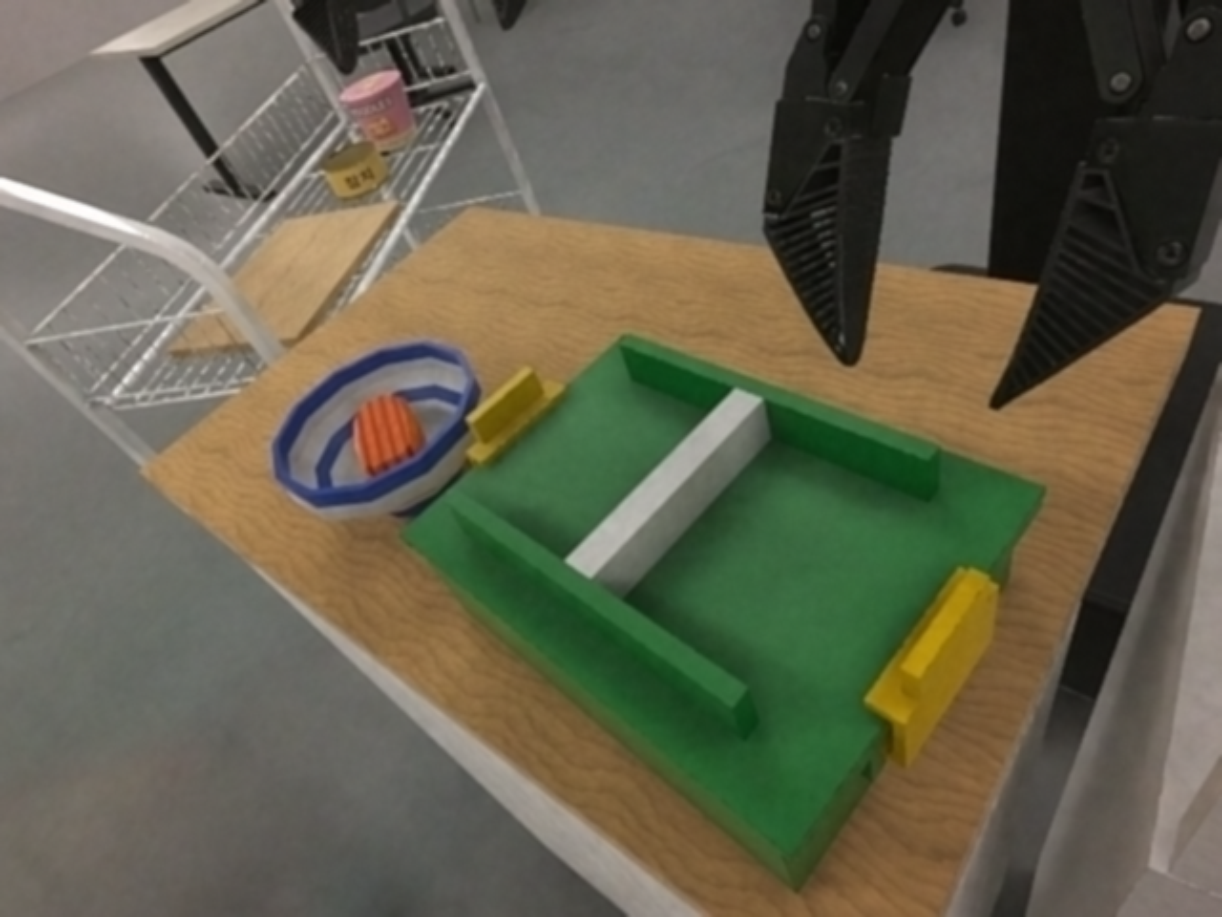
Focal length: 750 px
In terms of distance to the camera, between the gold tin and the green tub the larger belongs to the gold tin.
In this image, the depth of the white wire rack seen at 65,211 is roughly 56.1 centimetres.
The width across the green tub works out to 14.7 centimetres.
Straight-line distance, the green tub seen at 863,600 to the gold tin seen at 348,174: 89.3 centimetres.
